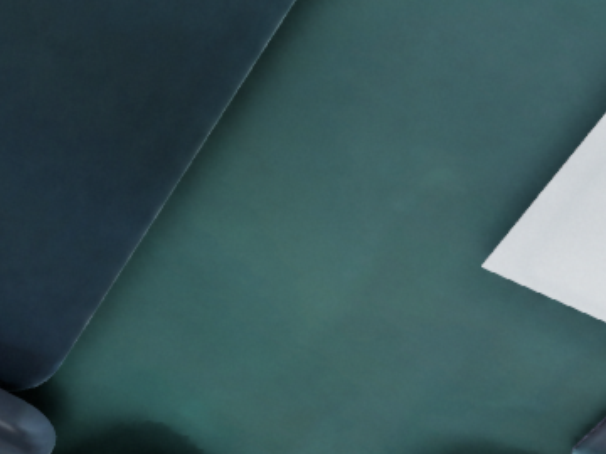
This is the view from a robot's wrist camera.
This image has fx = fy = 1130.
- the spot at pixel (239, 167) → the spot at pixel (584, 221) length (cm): 5
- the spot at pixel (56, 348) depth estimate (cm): 18
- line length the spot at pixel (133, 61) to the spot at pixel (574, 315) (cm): 8
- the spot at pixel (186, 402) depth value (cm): 19
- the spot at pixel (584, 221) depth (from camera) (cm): 16
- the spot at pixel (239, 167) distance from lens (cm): 16
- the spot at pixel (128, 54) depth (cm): 14
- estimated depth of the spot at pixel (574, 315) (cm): 17
